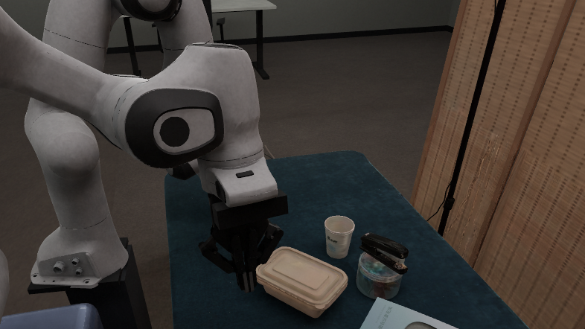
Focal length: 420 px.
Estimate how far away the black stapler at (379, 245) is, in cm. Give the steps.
Actual span ≈ 10.8 cm
Opposite edges: (362, 235), (404, 261)
Span in the image = √((404 - 362)² + (261 - 235)²) = 49 px
Distance from the camera = focal length × actual span / span in the image = 420 × 10.8 / 49 = 92.6 cm
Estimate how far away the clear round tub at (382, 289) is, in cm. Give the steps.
Actual span ≈ 9.5 cm
Opposite edges: (355, 280), (398, 290)
Span in the image = √((398 - 355)² + (290 - 280)²) = 44 px
Distance from the camera = focal length × actual span / span in the image = 420 × 9.5 / 44 = 90.7 cm
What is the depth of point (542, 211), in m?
1.446
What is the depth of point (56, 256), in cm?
95.0
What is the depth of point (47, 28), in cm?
74.3
